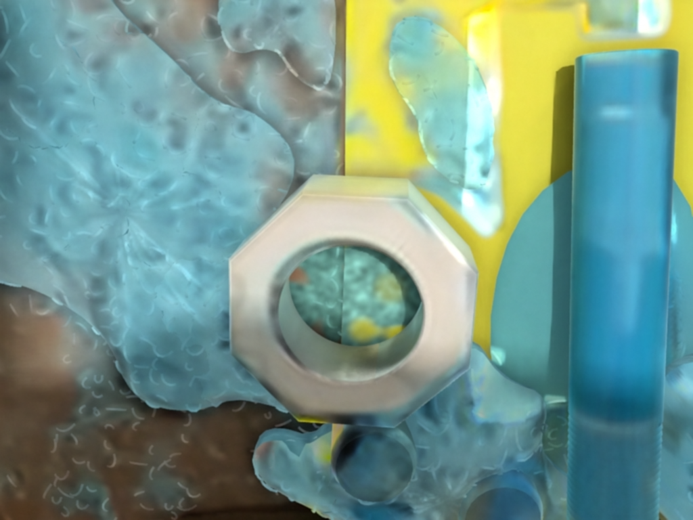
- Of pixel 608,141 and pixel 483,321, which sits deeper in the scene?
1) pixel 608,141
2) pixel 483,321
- 2)
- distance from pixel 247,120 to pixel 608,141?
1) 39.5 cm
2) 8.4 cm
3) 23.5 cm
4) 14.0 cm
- 2)
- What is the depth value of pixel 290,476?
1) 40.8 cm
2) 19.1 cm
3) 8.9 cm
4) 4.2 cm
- 2)
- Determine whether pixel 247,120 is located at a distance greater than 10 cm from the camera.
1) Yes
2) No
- 1)
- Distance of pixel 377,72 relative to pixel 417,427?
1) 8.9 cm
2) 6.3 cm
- 1)
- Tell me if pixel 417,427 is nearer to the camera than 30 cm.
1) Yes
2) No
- 1)
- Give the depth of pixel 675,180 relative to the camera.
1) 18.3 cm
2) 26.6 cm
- 1)
